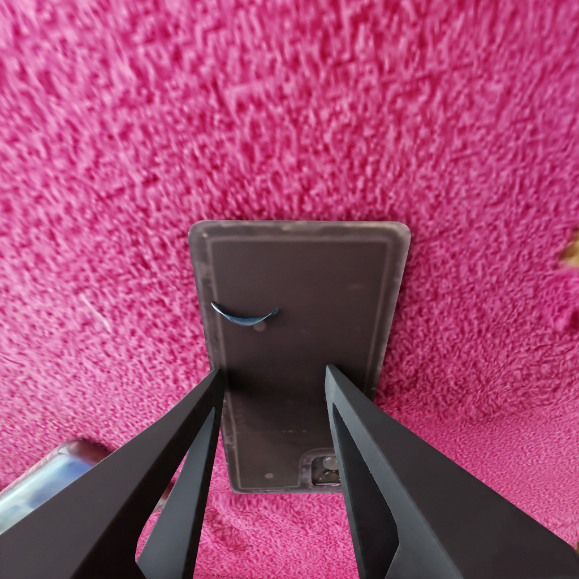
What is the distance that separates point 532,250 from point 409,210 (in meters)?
0.057

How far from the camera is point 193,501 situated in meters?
0.076

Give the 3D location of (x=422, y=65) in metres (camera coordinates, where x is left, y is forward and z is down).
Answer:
(-0.039, 0.071, -0.065)

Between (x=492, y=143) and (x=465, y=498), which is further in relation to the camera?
(x=492, y=143)

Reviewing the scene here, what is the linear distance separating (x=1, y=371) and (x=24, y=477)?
2.94 inches

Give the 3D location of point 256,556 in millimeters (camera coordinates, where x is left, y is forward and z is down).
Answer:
(28, 214, 232)

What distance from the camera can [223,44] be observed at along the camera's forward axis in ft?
0.226

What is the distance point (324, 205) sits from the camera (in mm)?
87

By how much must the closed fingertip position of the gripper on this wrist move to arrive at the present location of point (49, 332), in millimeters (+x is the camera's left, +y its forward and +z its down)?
(100, 2, -19)

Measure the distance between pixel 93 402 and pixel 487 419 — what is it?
8.49 inches

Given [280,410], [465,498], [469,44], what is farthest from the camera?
[280,410]

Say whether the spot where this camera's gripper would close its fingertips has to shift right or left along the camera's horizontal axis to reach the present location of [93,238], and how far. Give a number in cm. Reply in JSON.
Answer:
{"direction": "left", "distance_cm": 6.7}

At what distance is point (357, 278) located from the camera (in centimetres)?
8.9

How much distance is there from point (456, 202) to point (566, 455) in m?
0.196

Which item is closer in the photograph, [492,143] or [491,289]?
[492,143]

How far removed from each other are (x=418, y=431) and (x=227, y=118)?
17.5 cm

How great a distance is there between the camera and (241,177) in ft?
0.272

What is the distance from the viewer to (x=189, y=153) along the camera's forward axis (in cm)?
8.0

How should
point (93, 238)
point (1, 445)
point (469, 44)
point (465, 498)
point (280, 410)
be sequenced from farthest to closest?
1. point (1, 445)
2. point (280, 410)
3. point (93, 238)
4. point (469, 44)
5. point (465, 498)

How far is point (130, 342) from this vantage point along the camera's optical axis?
113 mm

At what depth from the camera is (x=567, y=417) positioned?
5.57 inches

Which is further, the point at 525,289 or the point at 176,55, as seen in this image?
the point at 525,289

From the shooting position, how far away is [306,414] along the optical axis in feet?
0.390

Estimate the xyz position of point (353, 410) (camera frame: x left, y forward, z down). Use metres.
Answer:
(-0.018, 0.070, 0.035)

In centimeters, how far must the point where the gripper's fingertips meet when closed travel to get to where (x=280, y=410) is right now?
2.2

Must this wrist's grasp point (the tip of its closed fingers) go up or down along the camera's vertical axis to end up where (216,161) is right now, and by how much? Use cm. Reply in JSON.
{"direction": "up", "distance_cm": 8.1}

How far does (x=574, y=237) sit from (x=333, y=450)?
0.466 ft
